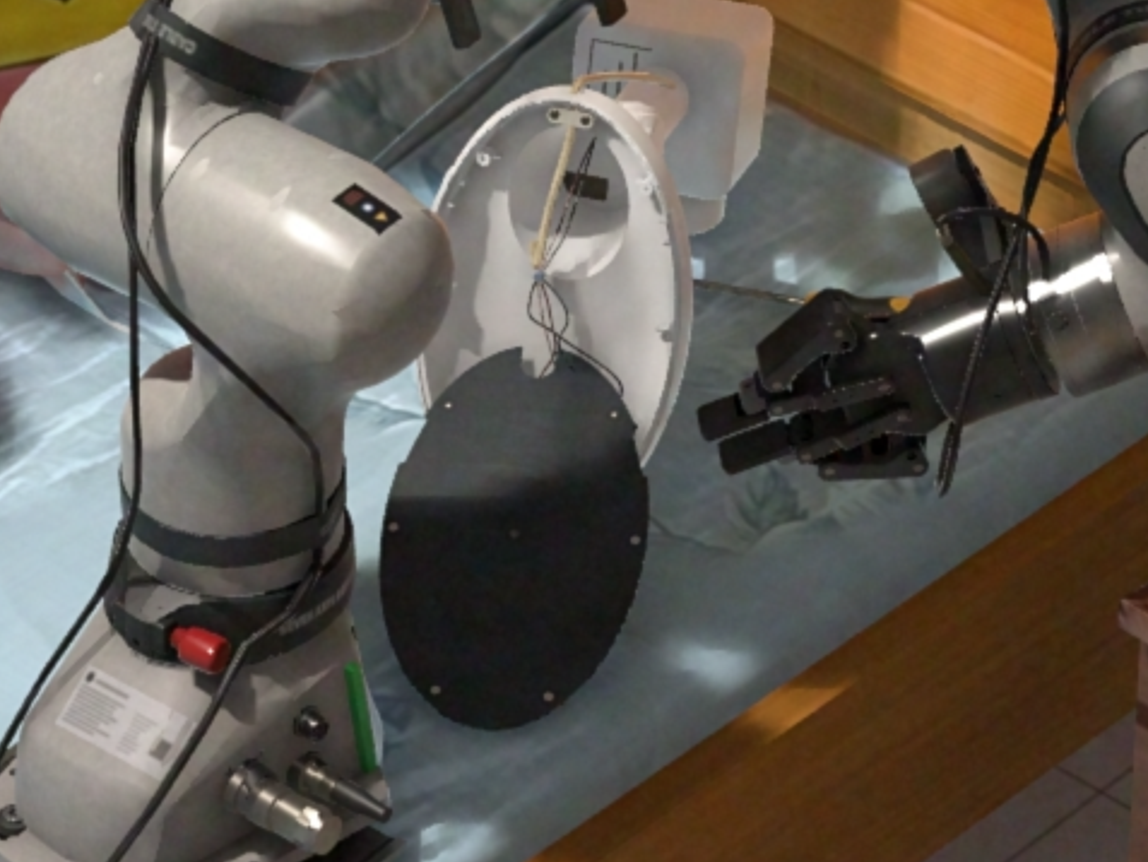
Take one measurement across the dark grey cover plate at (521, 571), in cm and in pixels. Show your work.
Actual size ~ 14.4 cm
Edges: (383, 516), (644, 560)
Size in the image = sqrt((644 - 383)**2 + (560 - 516)**2) = 265 px
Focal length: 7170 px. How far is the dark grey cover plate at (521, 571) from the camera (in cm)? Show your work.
Depth = focal length * actual size / size in the image = 7170 * 14.4 / 265 = 389.6 cm
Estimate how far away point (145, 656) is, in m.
3.582
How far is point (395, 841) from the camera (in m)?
3.662
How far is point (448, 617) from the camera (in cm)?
379.1
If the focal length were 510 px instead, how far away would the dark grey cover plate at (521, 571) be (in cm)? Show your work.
Depth = focal length * actual size / size in the image = 510 * 14.4 / 265 = 27.7 cm
